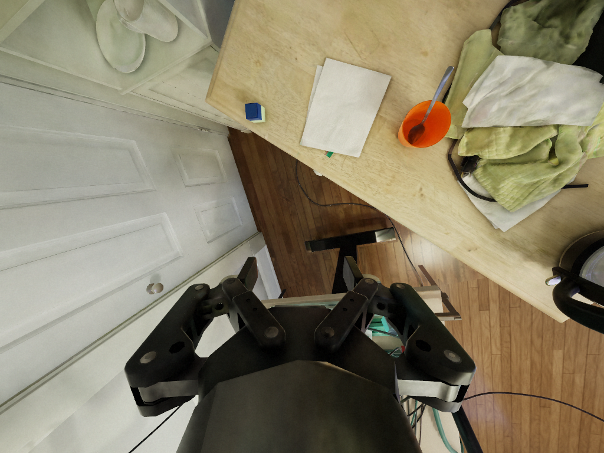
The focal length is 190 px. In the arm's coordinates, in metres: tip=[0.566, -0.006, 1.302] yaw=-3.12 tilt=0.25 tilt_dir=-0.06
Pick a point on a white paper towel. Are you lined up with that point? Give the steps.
White paper towel: at (355, 93)
Where the gripper would land: (345, 182)
Error right in the image ≈ 0.037 m
Error up in the image ≈ 0.244 m
Image right, in the arm's axes = (cos(yaw), sin(yaw)) = (cos(-3.12), sin(-3.12)) = (-1.000, -0.022)
Image up, in the arm's axes = (-sin(yaw), cos(yaw)) = (0.022, -1.000)
Move = error right * image right + error up * image up = 0.037 * (-1.000, -0.022) + 0.244 * (0.022, -1.000) = (-0.032, -0.245) m
Goal = tip + move = (0.566, -0.006) + (-0.032, -0.245) = (0.534, -0.251) m
Length of the move = sqrt((-0.032)^2 + (-0.245)^2) = 0.247 m
Lined up (within 0.02 m)? 0.247 >= 0.02, so no
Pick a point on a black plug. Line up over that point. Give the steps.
Black plug: at (466, 163)
Where the gripper would land: (345, 182)
Error right in the image ≈ 0.267 m
Error up in the image ≈ 0.098 m
Image right, in the arm's axes = (cos(yaw), sin(yaw)) = (cos(-3.12), sin(-3.12)) = (-1.000, -0.022)
Image up, in the arm's axes = (-sin(yaw), cos(yaw)) = (0.022, -1.000)
Move = error right * image right + error up * image up = 0.267 * (-1.000, -0.022) + 0.098 * (0.022, -1.000) = (-0.265, -0.104) m
Goal = tip + move = (0.566, -0.006) + (-0.265, -0.104) = (0.301, -0.110) m
Length of the move = sqrt((-0.265)^2 + (-0.104)^2) = 0.285 m
Lined up before the move (within 0.02 m)? 0.285 >= 0.02, so no
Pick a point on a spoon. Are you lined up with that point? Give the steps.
Spoon: at (417, 133)
Where the gripper would land: (345, 182)
Error right in the image ≈ 0.166 m
Error up in the image ≈ 0.156 m
Image right, in the arm's axes = (cos(yaw), sin(yaw)) = (cos(-3.12), sin(-3.12)) = (-1.000, -0.022)
Image up, in the arm's axes = (-sin(yaw), cos(yaw)) = (0.022, -1.000)
Move = error right * image right + error up * image up = 0.166 * (-1.000, -0.022) + 0.156 * (0.022, -1.000) = (-0.163, -0.160) m
Goal = tip + move = (0.566, -0.006) + (-0.163, -0.160) = (0.403, -0.166) m
Length of the move = sqrt((-0.163)^2 + (-0.160)^2) = 0.228 m
Lined up (within 0.02 m)? 0.228 >= 0.02, so no
